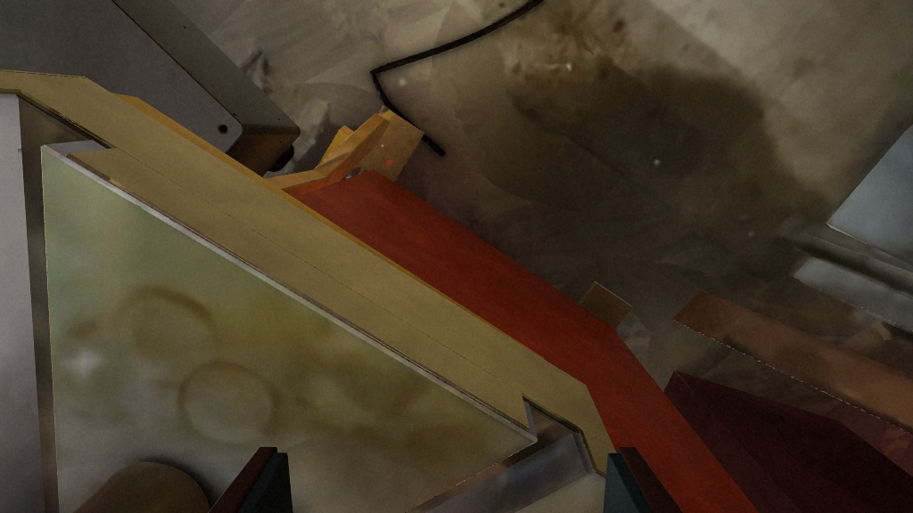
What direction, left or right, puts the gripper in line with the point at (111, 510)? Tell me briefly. Hmm, left.
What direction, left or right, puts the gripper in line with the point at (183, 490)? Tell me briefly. Hmm, left.
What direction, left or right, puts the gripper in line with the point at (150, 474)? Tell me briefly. Hmm, left.
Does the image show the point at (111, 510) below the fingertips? Yes.
